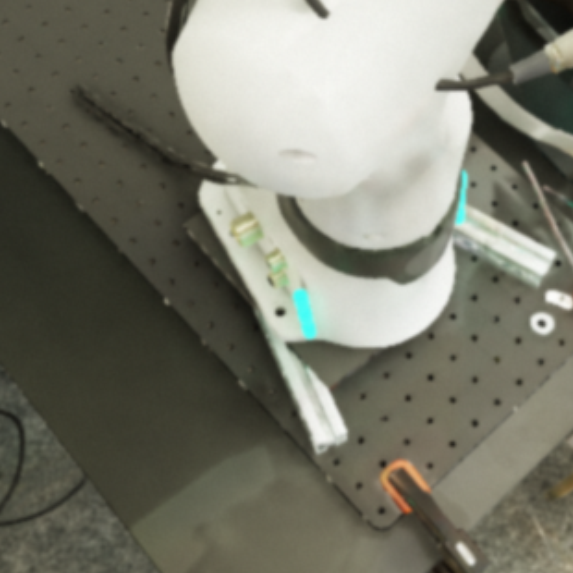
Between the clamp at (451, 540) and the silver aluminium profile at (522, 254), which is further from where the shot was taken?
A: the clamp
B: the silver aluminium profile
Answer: B: the silver aluminium profile
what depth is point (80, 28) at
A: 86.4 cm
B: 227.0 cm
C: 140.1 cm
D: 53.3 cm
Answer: A: 86.4 cm
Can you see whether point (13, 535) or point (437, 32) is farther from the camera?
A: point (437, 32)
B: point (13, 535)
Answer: B: point (13, 535)
